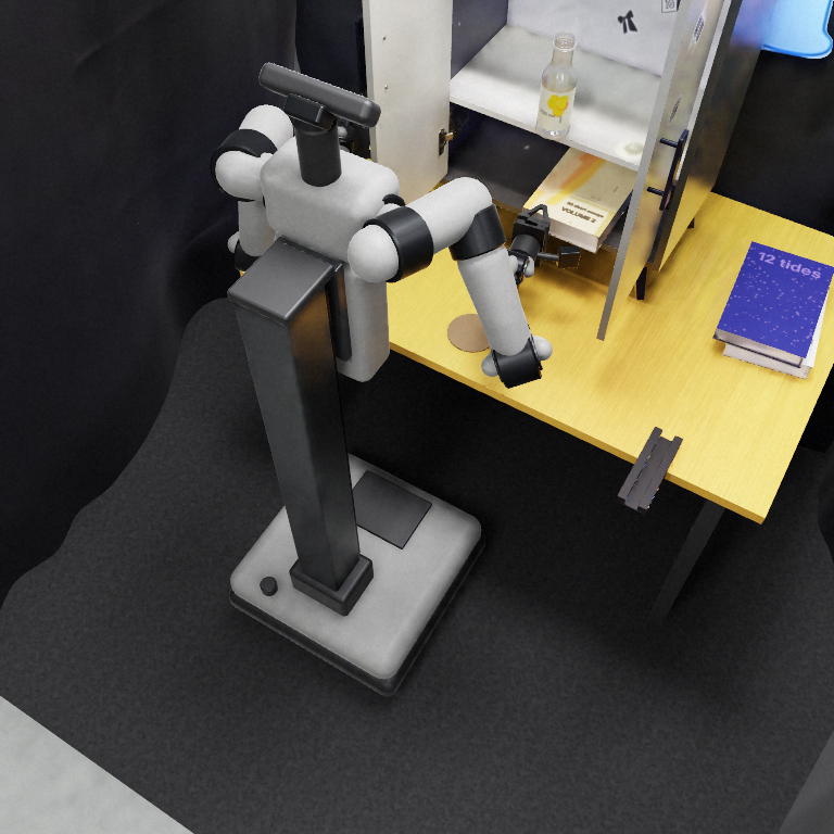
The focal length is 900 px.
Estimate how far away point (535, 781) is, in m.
2.086
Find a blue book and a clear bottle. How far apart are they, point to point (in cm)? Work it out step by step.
Blue book: pixel (759, 320), depth ~ 182.5 cm
Clear bottle: pixel (559, 93), depth ~ 166.4 cm
Difference in the image plane ~ 58.9 cm
Depth difference = 182.5 - 166.4 = 16.1 cm
Distance = sqrt(difference in the image plane**2 + depth difference**2) = sqrt(58.9**2 + 16.1**2) = 61.1 cm
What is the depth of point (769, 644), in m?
2.272
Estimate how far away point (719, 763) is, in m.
2.106
